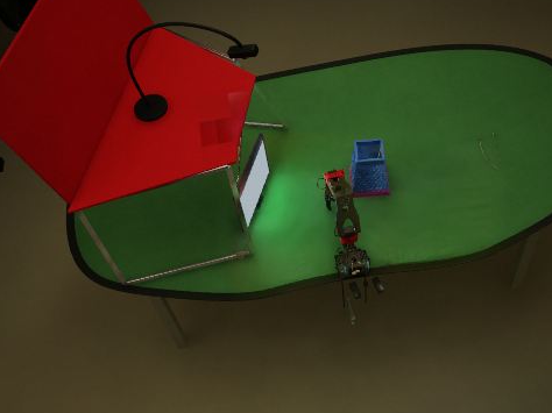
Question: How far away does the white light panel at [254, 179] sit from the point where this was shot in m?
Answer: 2.24

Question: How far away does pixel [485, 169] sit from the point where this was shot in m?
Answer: 2.30

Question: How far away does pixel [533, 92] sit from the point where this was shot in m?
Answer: 2.46

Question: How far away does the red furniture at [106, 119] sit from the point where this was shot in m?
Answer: 1.98

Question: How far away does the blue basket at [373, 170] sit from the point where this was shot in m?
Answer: 2.21

